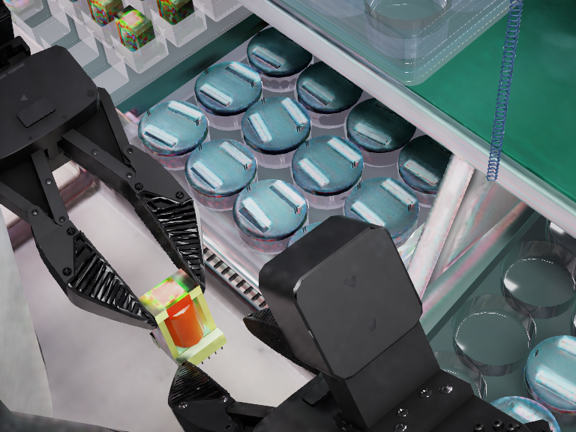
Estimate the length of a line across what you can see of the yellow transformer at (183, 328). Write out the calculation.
Actual span ~ 5.4 cm
Opposite edges: (160, 282), (200, 362)
Span in the image = sqrt((200 - 160)**2 + (362 - 282)**2) = 89 px
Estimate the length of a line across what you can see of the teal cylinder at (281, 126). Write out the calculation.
Actual span ~ 6.1 cm
Opposite edges: (241, 126), (310, 126)
Span in the image = 310 - 241 = 69 px
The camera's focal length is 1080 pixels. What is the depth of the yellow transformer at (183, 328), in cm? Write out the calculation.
Depth = focal length * actual span / span in the image = 1080 * 5.4 / 89 = 65.5 cm
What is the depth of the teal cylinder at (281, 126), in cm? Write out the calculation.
Depth = focal length * actual span / span in the image = 1080 * 6.1 / 69 = 95.5 cm
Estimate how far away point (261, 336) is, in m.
0.62
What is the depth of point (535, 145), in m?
0.72
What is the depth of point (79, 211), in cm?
108.6
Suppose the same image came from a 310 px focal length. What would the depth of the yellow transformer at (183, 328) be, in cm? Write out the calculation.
Depth = focal length * actual span / span in the image = 310 * 5.4 / 89 = 18.8 cm
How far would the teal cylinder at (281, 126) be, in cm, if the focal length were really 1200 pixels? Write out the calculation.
Depth = focal length * actual span / span in the image = 1200 * 6.1 / 69 = 106.1 cm
